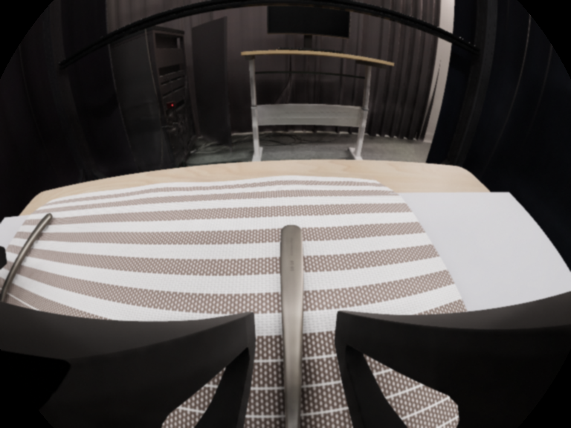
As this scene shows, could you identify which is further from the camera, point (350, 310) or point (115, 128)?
point (115, 128)

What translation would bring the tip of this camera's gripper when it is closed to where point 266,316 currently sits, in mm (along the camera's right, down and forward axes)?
(-13, 7, 24)

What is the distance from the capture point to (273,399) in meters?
0.065

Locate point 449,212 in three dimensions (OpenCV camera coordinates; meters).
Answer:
(0.145, -0.001, 0.154)

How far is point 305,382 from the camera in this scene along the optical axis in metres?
0.071

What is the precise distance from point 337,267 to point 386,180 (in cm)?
15.4

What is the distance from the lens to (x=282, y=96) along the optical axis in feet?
5.698

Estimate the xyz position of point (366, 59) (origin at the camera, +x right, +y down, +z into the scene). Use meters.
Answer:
(0.405, -0.768, 0.841)

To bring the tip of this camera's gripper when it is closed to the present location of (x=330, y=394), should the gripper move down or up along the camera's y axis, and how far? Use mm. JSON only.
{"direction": "down", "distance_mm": 33}

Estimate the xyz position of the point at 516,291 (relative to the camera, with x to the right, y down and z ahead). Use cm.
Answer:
(17.2, 5.8, 8.8)

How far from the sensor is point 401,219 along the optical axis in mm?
145

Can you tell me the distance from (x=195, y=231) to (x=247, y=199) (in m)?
0.046

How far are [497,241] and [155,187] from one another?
0.326m

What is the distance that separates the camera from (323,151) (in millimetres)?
1636

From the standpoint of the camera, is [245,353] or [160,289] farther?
[160,289]

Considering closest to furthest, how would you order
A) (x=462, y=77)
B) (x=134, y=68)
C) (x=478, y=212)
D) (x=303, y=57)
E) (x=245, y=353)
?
(x=245, y=353) → (x=478, y=212) → (x=462, y=77) → (x=134, y=68) → (x=303, y=57)

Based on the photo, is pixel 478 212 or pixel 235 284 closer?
pixel 235 284

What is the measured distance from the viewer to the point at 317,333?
88 millimetres

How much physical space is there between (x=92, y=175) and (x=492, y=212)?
4.926 feet

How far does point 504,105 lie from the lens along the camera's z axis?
0.696 meters

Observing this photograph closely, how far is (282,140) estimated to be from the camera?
5.938ft

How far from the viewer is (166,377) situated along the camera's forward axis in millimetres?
17

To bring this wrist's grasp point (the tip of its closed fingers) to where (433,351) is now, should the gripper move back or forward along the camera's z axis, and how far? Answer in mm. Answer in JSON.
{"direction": "back", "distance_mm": 50}

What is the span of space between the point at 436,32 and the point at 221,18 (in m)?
1.238

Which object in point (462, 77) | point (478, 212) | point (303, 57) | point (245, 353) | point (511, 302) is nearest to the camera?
point (245, 353)

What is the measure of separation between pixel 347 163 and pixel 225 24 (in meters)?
1.429

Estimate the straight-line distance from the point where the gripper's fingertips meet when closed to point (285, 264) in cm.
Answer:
4.5
